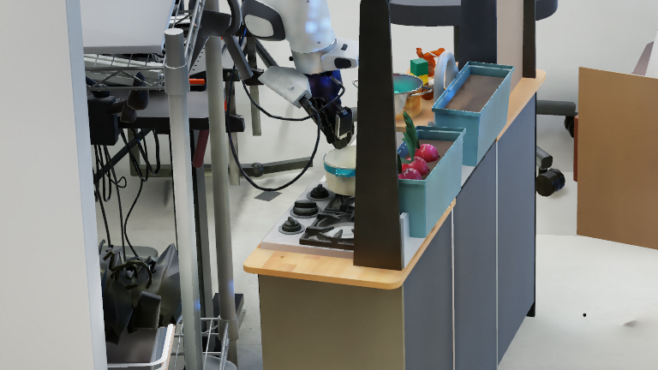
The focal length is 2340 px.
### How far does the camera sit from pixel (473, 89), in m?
4.61 m

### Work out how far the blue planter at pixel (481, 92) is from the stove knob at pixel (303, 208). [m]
0.46 m

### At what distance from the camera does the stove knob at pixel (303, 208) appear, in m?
4.39 m

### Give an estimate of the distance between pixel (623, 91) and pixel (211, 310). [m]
1.15 m

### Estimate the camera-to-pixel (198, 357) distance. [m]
3.23 m

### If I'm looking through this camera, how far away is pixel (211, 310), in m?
5.07 m

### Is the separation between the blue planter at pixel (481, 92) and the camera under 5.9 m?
Yes

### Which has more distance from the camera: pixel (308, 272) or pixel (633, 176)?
Pixel (633, 176)

